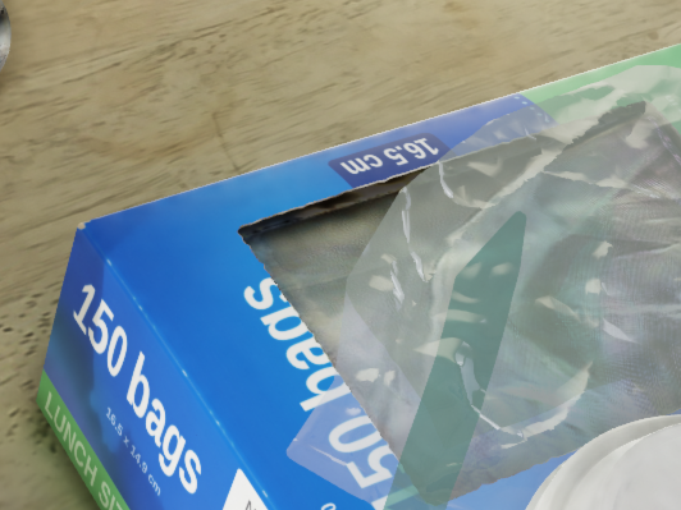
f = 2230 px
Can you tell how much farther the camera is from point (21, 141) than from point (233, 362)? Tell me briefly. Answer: by 13.8 cm
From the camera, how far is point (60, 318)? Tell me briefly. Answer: Roughly 56.4 cm.
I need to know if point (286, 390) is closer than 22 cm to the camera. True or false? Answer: False
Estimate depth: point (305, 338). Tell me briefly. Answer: Depth: 52.3 cm.
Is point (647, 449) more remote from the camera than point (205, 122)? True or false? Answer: False
